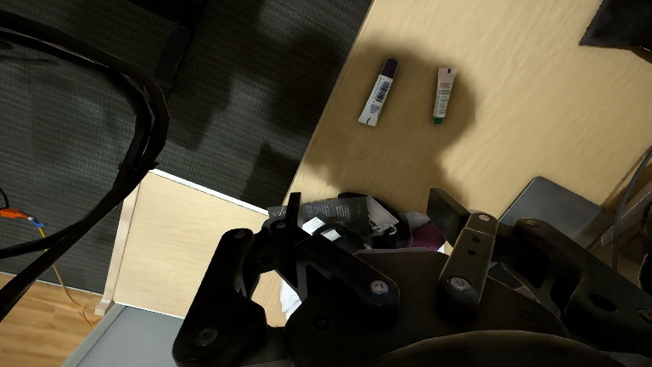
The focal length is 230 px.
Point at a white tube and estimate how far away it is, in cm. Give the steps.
Position in the image: (377, 101)
Edges: (366, 123), (388, 77)
Apparent size = sqrt((388 - 366)^2 + (123 - 77)^2) = 51 px
Real size: about 6.3 cm
Depth = focal length * real size / apparent size = 230 * 6.3 / 51 = 28.4 cm
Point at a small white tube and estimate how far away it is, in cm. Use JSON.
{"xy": [444, 89], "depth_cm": 30.7}
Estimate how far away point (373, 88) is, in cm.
30.1
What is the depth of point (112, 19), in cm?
86.5
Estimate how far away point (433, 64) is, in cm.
30.5
